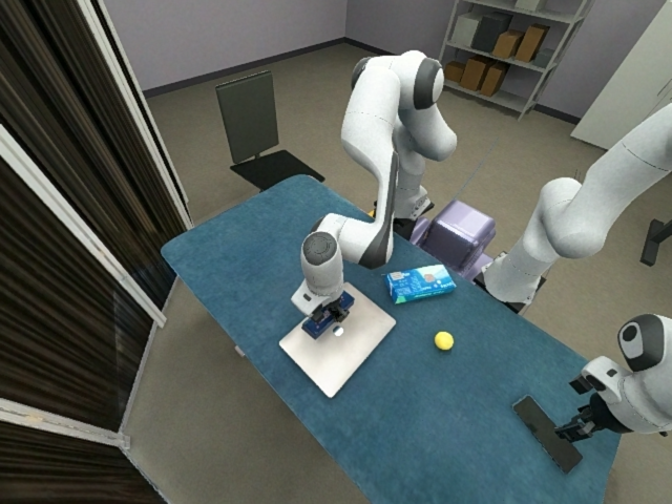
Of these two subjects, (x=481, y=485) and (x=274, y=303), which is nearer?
(x=481, y=485)

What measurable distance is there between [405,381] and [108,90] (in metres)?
1.490

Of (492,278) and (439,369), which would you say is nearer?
(439,369)

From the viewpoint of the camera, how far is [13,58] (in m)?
0.799

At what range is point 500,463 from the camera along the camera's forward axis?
2.302 ft

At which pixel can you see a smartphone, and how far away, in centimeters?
(565,457), 71.0 centimeters

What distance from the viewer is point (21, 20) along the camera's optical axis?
2.663ft

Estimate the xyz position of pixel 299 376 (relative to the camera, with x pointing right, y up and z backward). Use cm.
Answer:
(-9.9, -34.1, -80.1)

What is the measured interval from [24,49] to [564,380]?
5.899 ft

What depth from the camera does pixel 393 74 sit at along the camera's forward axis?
1.952 feet

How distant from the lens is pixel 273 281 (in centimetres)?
98.9

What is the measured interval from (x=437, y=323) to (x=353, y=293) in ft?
0.925

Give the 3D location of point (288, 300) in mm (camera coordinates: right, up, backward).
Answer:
(-155, -158, -947)

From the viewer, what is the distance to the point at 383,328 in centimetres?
89.5

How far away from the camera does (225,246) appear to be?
3.525 feet

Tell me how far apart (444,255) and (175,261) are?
1053 millimetres

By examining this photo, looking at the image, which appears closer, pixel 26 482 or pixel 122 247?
pixel 26 482

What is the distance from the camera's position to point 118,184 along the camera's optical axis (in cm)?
121.4

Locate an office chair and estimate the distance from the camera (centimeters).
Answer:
(247,116), 167.1 centimeters
